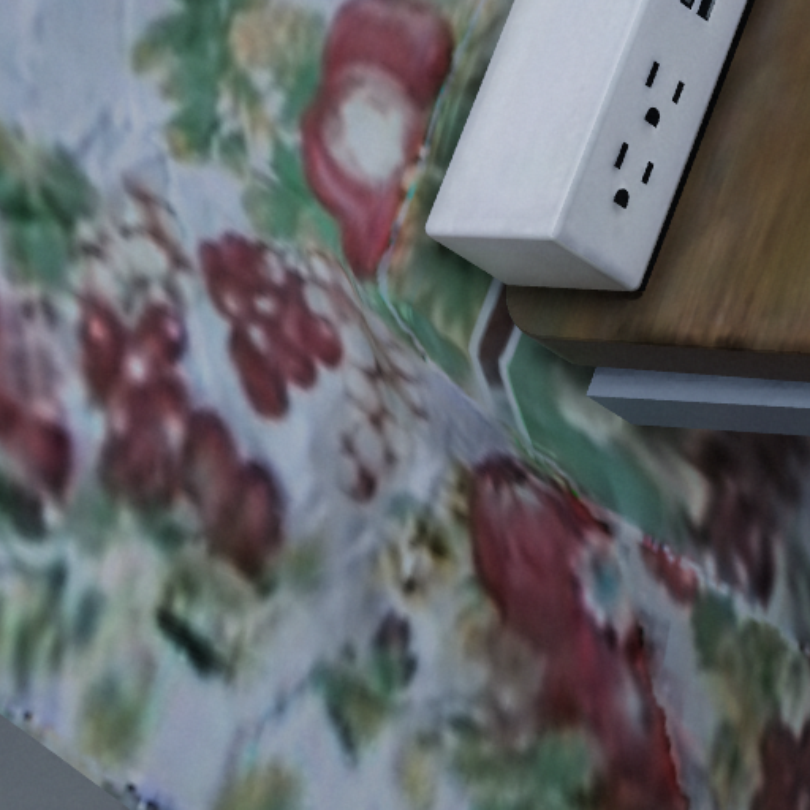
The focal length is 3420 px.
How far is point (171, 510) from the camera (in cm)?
101.6
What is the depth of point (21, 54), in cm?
104.4
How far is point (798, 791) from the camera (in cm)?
121.0
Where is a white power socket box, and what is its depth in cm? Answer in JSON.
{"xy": [605, 95], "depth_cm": 112.2}
